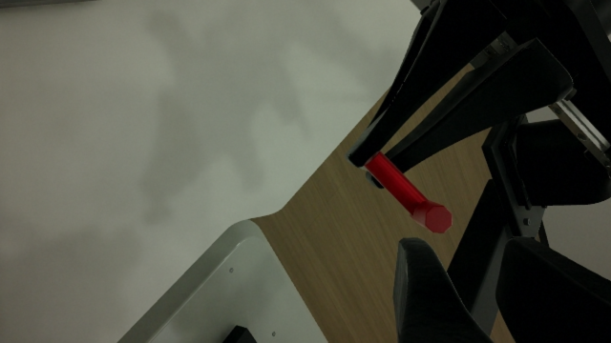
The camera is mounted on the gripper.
Please tell me the depth of the red bent cylinder @ (x=423, y=207) as seen from the camera. Measure in mm. Leave out the unit.

150

Where along the depth axis is the surface at (x=346, y=215), counting from the camera? Measure in mm. Leave out the unit.

1650

From where this photo was taken, how far away is the surface at (x=426, y=310)? Measure in mm. Leave out the unit.

79

Camera distance of the surface at (x=201, y=315)? Measure in mm. Leave out the unit.

688

Along the viewing direction, how far away is the surface at (x=7, y=140)? Measure in mm. Leave out the unit.

230

Can you tell how far the surface at (x=498, y=234) is from the camera? Measure in mm. Leave out the unit.

514

